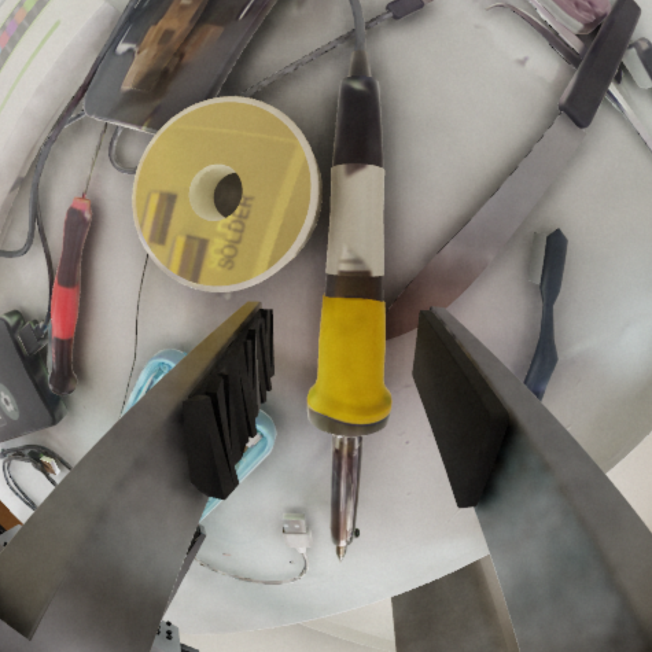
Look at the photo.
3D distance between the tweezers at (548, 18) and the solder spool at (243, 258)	6 inches
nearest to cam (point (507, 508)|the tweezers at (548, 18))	point (507, 508)
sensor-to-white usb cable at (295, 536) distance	6 inches
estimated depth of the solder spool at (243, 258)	4 inches
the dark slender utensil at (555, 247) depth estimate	4 inches
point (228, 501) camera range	6 inches
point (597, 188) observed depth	4 inches
